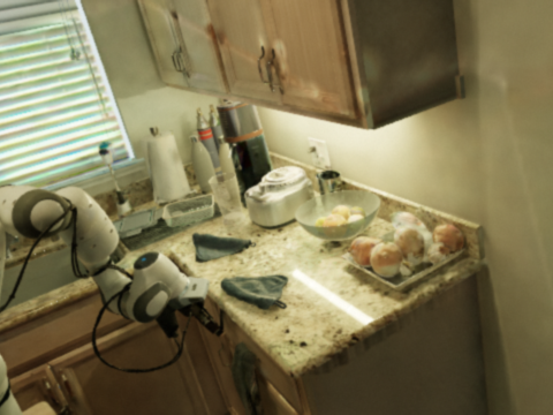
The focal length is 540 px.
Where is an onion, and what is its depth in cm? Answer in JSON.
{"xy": [411, 246], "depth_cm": 153.2}
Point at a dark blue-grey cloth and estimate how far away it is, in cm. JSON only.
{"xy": [255, 294], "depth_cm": 156.9}
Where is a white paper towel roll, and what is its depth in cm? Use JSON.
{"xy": [171, 183], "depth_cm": 239.3}
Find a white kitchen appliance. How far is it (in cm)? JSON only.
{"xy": [277, 203], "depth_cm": 193.3}
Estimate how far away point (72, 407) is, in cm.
191.7
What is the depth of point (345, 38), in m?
1.20
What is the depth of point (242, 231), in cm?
203.2
